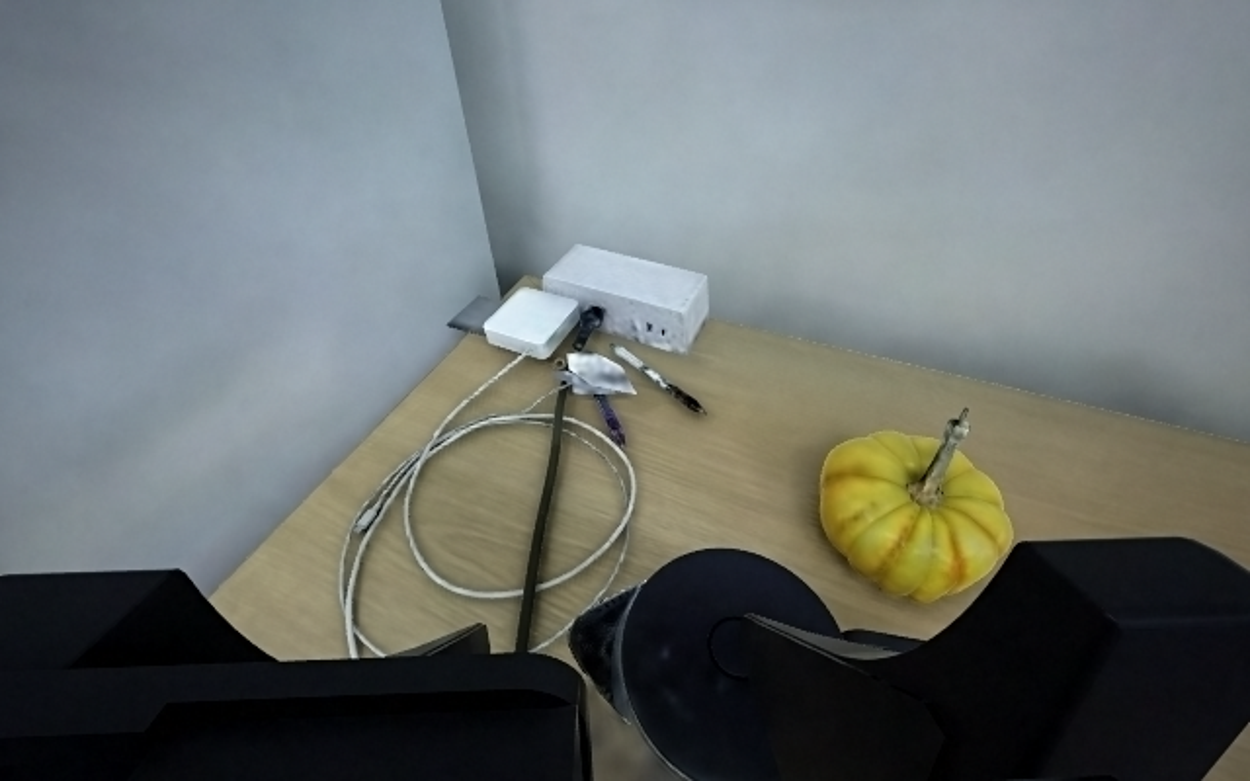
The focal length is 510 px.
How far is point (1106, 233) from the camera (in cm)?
49.2
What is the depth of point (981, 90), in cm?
45.7
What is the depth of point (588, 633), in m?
0.19
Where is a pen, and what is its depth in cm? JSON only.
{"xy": [678, 393], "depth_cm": 50.9}
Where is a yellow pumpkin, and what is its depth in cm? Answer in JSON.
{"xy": [916, 534], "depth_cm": 34.0}
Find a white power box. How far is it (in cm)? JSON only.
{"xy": [631, 295], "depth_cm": 54.5}
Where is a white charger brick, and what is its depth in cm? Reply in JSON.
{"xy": [528, 321], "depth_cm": 55.2}
